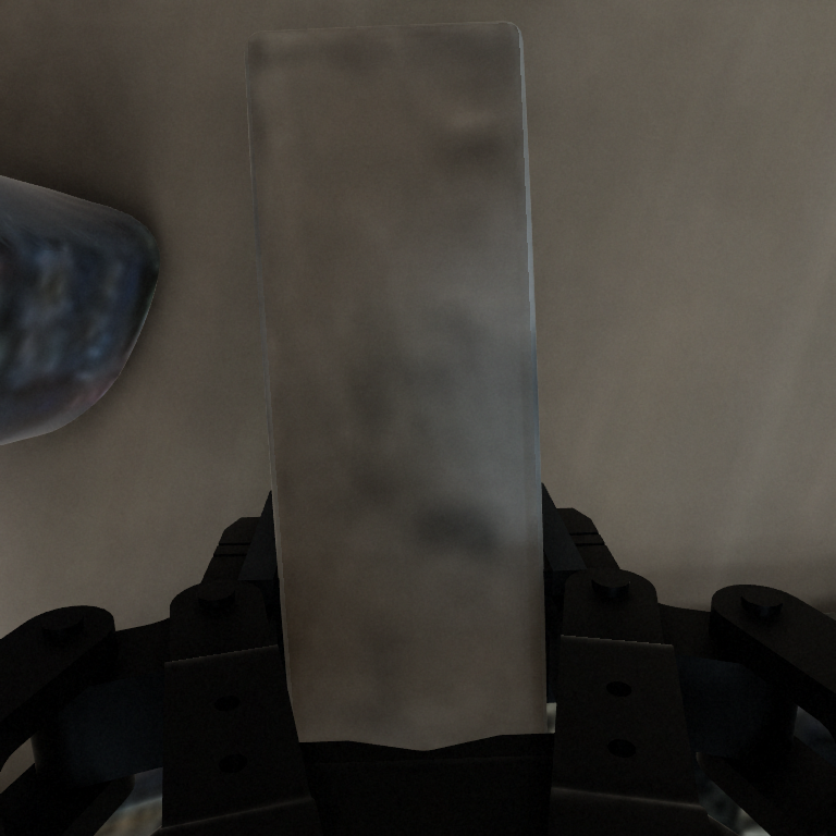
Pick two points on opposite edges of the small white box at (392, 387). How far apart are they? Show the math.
True size ≈ 3.7 cm
Edges: (264, 394), (537, 381)
Size in pixels = √((537 − 264)² + (394 − 381)²) = 273 px
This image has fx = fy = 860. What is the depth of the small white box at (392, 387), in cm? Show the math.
Distance from the camera = focal length × true size / size in pixels = 860 × 3.7 / 273 = 11.7 cm
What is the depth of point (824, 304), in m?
0.24
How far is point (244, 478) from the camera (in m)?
0.24
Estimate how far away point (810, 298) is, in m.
0.24
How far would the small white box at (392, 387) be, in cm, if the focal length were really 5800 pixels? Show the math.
Distance from the camera = focal length × true size / size in pixels = 5800 × 3.7 / 273 = 78.6 cm
